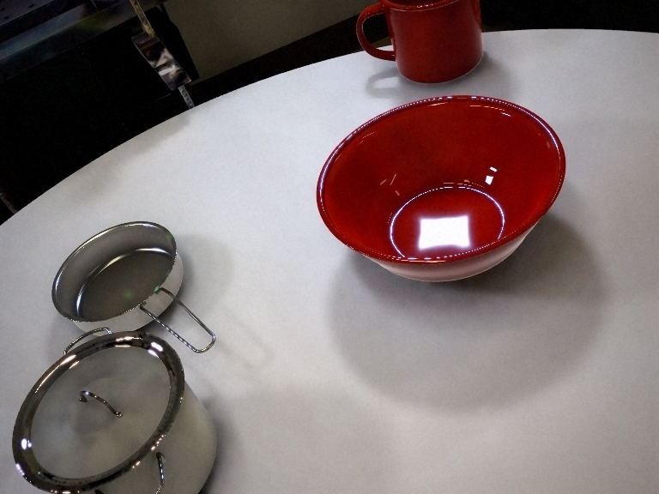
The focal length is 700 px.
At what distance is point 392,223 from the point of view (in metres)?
0.511

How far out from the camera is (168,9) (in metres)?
1.852

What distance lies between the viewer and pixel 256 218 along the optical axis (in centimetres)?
55.9

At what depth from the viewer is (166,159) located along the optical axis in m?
0.646

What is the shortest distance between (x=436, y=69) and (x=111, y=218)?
0.311 meters

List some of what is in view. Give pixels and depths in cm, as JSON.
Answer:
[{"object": "red mug", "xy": [420, 26], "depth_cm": 57.8}, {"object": "red bowl", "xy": [432, 153], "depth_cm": 52.5}, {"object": "silver small pan", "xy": [124, 285], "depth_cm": 54.2}]

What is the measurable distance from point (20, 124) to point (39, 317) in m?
0.781

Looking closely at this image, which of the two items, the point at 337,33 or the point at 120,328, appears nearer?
the point at 120,328

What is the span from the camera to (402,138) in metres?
0.521

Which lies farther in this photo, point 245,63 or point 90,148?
point 245,63

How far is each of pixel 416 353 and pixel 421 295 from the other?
0.046 meters

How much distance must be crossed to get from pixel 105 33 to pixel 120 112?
0.509 feet

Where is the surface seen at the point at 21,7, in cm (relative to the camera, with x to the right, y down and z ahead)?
(-29.0, -22.6, 65.5)

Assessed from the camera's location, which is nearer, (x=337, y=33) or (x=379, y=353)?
(x=379, y=353)

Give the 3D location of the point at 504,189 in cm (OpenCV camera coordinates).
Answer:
(12.5, -4.1, 49.7)

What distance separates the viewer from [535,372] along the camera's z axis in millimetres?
405

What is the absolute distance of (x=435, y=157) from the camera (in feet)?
1.722

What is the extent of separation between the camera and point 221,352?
47.3cm
